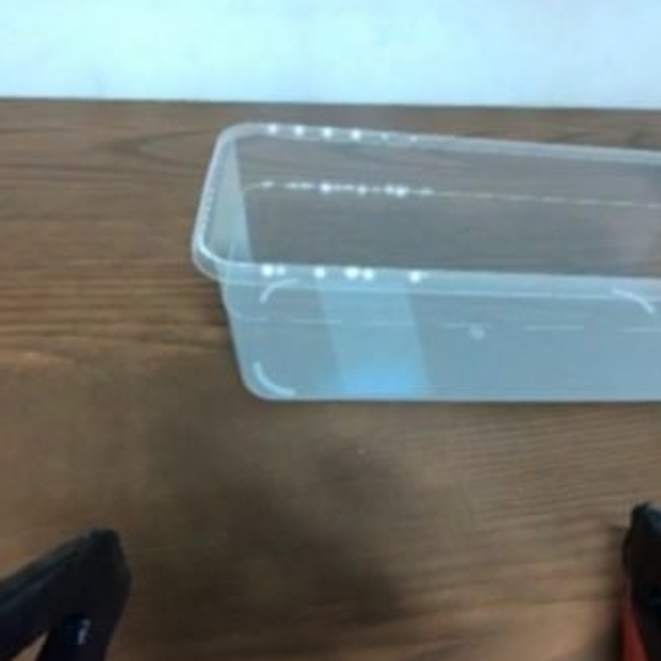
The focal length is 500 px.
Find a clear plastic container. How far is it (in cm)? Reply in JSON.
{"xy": [365, 274], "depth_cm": 20.5}
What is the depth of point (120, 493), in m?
0.24
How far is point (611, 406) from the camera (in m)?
0.31
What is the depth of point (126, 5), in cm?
44.8
